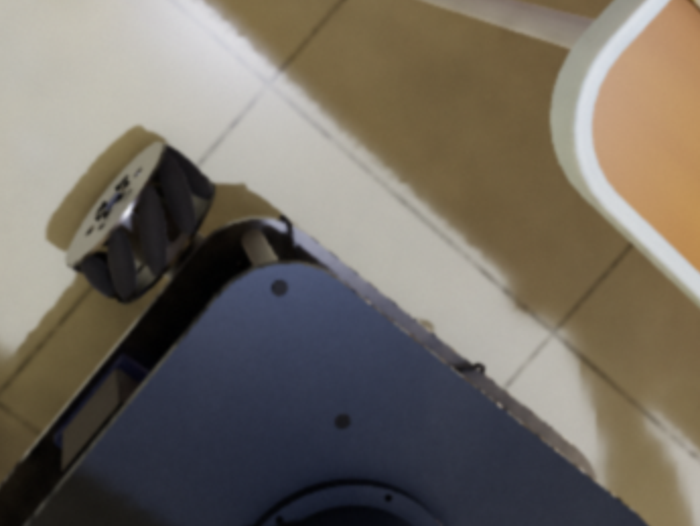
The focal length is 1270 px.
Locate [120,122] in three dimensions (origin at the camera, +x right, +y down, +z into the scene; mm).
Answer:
(-216, -132, 1179)

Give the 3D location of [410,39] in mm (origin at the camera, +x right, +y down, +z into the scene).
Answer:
(59, -216, 1219)

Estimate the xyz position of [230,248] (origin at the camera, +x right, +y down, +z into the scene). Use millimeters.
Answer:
(-104, -13, 1101)

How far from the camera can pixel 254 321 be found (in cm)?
98.2

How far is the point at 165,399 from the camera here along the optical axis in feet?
3.228

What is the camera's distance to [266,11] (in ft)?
3.870

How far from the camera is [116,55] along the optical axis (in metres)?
1.160

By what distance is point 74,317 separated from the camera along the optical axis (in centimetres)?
122.4

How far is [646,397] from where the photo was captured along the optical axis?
54.71 inches

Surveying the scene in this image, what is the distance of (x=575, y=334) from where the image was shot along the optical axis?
134.9 cm

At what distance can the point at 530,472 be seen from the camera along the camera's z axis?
42.26 inches

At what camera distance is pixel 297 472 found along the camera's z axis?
1026 millimetres
